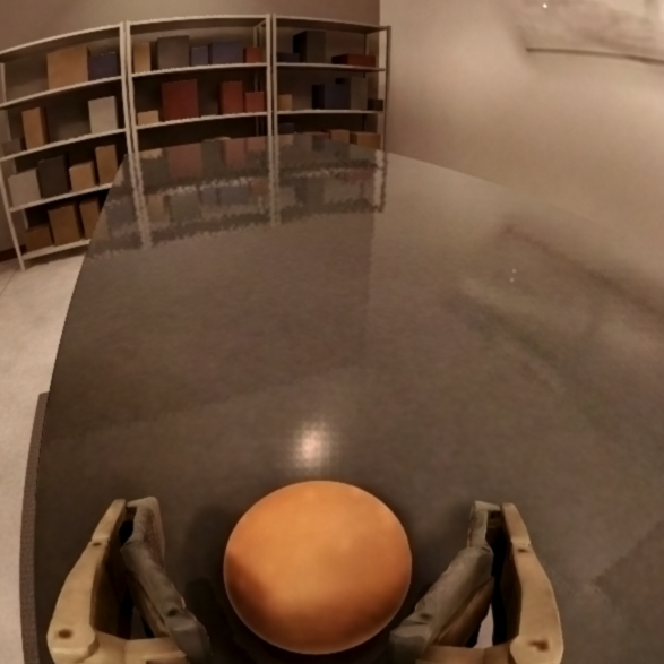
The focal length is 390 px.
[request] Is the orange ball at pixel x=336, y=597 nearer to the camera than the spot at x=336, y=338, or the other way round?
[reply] the orange ball at pixel x=336, y=597
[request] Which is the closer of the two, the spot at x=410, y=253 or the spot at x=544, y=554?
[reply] the spot at x=544, y=554
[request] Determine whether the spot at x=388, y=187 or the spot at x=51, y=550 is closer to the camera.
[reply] the spot at x=51, y=550
